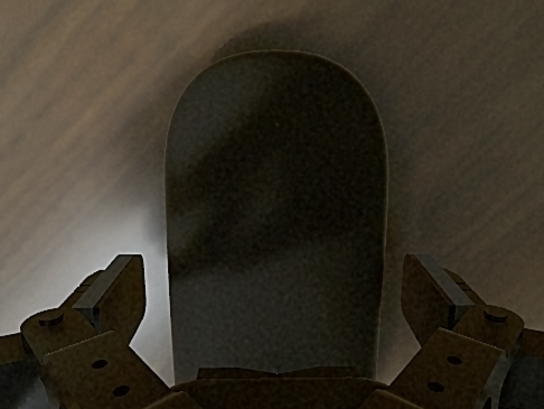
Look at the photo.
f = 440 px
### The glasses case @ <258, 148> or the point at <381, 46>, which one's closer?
That's the glasses case @ <258, 148>.

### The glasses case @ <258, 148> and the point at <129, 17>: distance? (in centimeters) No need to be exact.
~7 centimeters

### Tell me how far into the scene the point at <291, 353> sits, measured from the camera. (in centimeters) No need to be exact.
Maybe 14 centimeters.

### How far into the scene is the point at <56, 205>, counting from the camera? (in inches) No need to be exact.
Around 6 inches.

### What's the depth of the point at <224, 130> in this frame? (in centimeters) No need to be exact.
The camera is 12 centimeters from the point at <224, 130>.

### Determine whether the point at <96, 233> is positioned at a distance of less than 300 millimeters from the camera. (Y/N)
Y

